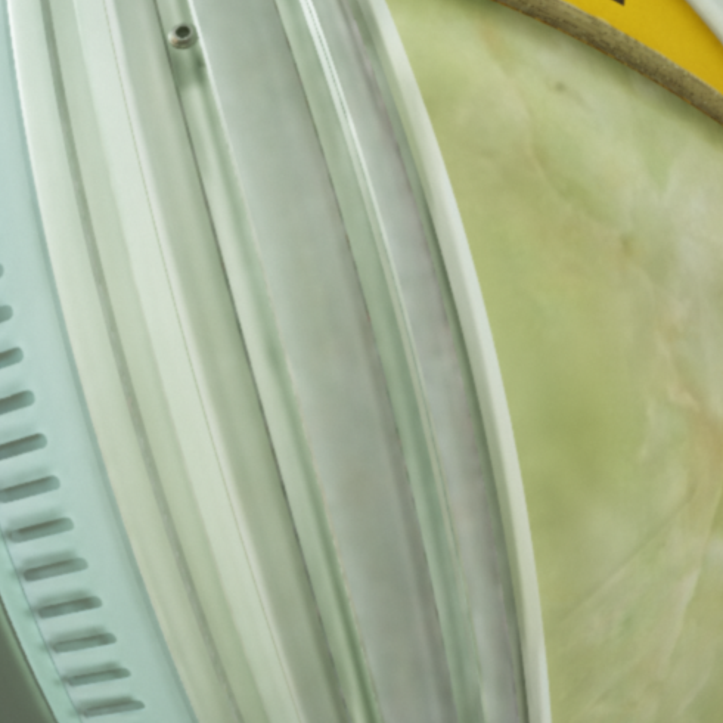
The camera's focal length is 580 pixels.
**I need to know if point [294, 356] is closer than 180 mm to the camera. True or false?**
True.

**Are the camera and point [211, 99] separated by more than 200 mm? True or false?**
False.

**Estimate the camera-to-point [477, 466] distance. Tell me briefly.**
From where the picture was taken, point [477, 466] is about 144 mm away.

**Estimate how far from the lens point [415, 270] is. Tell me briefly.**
Point [415, 270] appears at a camera distance of 140 mm.

